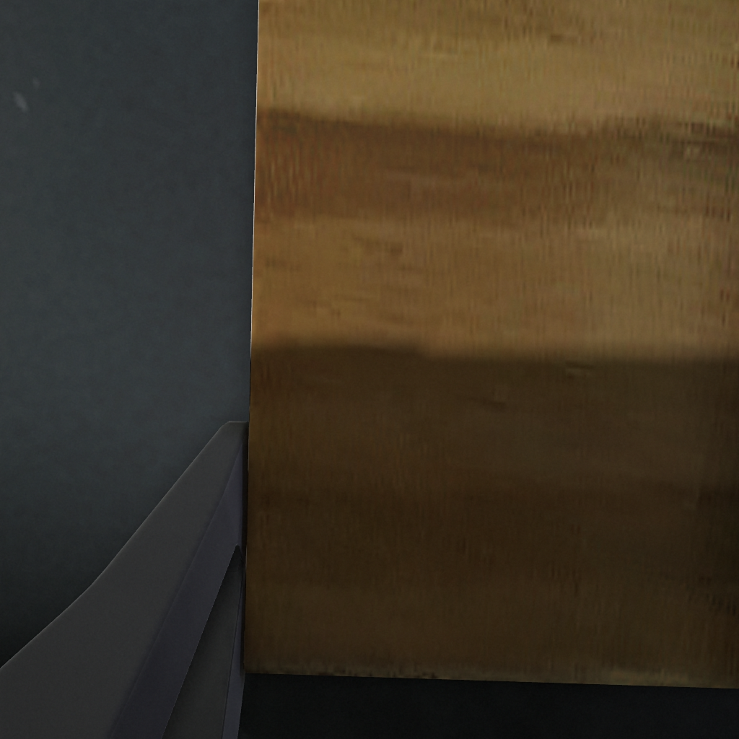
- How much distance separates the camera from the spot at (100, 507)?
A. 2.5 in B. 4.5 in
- B
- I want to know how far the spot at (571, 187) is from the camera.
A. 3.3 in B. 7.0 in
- A
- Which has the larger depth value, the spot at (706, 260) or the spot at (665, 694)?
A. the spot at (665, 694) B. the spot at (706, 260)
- A
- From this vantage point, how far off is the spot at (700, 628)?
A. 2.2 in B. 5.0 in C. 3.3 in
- C
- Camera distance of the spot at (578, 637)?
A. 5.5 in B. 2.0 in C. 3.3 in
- C
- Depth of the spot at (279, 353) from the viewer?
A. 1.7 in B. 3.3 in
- B
